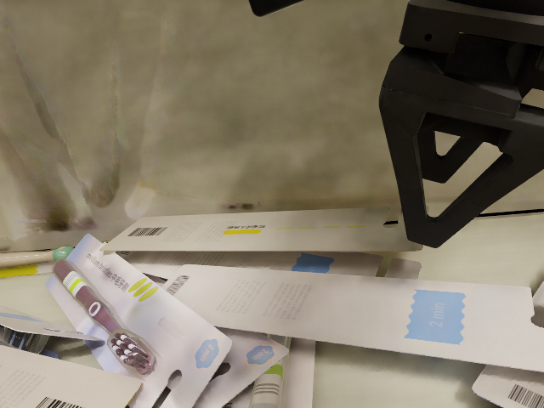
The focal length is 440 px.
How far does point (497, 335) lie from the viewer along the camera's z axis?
0.20 metres

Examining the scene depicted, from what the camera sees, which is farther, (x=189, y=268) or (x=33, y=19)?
(x=33, y=19)

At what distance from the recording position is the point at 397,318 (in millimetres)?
217

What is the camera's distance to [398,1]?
0.33 m

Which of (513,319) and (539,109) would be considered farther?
(513,319)

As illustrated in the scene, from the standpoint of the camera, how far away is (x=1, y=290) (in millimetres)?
378

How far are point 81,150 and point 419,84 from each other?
342 mm

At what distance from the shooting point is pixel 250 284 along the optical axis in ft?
0.89

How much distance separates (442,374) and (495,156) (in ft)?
0.71

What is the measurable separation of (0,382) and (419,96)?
0.797ft

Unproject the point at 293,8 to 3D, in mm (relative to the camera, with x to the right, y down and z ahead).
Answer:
(17, -153, 340)

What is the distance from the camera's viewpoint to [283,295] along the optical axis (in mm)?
254

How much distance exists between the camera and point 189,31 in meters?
0.36

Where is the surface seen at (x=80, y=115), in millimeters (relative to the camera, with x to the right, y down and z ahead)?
(-173, -80, 394)

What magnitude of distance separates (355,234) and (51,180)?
1.015 feet

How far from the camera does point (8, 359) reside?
0.24 metres

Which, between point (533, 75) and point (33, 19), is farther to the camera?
point (33, 19)
